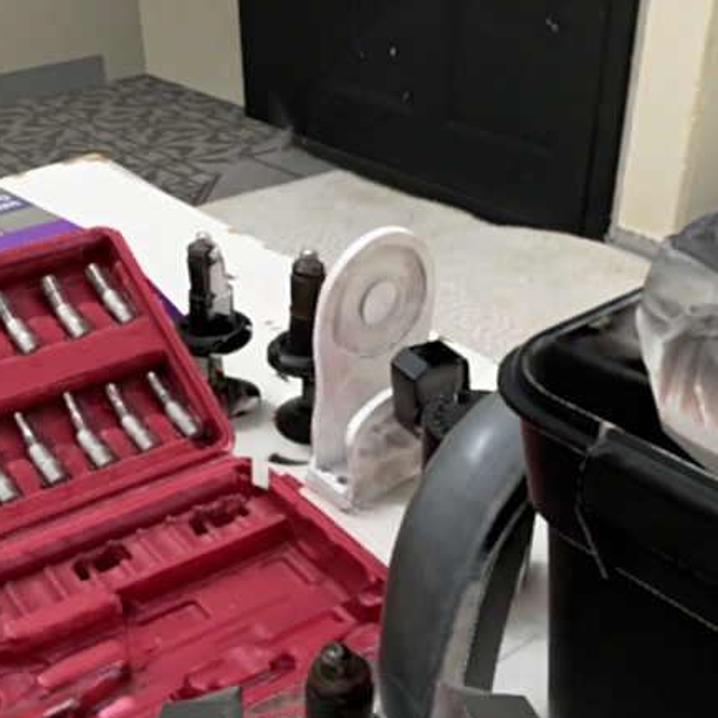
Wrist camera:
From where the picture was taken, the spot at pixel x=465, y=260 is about 1.99 m away.
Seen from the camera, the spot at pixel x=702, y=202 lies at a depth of 1.97 m.
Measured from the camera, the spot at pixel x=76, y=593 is 0.38 m away.
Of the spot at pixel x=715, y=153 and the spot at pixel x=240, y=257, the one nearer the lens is the spot at pixel x=240, y=257.
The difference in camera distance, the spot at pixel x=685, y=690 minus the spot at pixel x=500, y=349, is -1.44 m.
